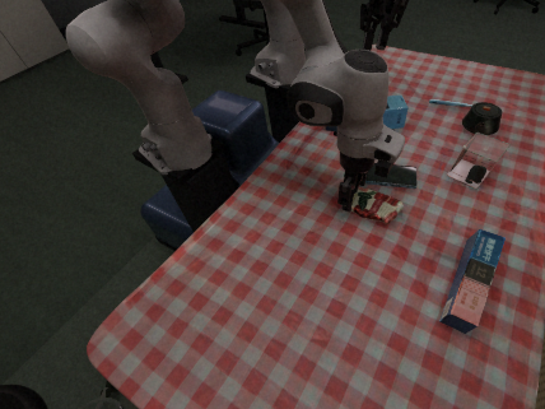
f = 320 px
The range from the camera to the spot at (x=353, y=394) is fifty centimetres.
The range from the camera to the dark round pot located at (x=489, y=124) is eighty-three centimetres.
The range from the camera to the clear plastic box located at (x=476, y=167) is seventy centimetres.
